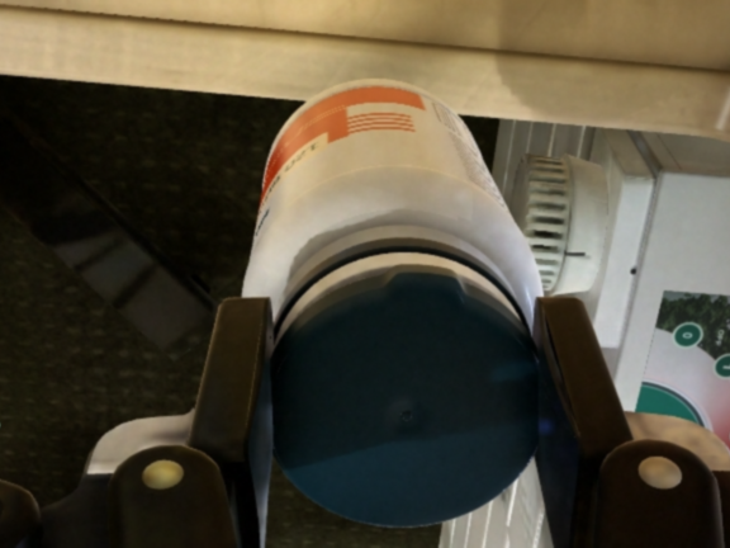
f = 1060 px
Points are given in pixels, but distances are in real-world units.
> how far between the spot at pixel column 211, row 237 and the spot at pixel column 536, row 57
820 millimetres
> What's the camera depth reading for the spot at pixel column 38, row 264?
1106 millimetres
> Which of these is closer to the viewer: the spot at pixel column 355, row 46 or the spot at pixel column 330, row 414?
the spot at pixel column 330, row 414
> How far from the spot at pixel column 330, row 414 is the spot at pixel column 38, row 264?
1020 millimetres
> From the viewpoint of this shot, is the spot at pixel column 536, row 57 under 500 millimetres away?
yes
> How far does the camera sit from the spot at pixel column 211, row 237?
1087 millimetres
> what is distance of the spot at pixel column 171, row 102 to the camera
1021 millimetres
